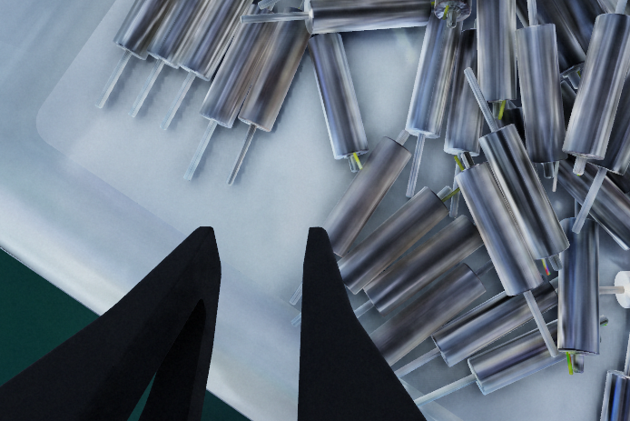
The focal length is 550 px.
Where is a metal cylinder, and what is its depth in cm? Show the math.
Pixel: (528, 211)
Edges: (466, 68), (559, 269)
Apparent span = √((559 - 466)² + (269 - 68)²) = 221 px
Physical span ≈ 8.3 cm
Distance from the camera = focal length × physical span / apparent span = 550 × 8.3 / 221 = 20.7 cm
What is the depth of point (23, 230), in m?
0.177
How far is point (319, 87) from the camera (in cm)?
22.5
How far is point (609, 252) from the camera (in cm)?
23.0
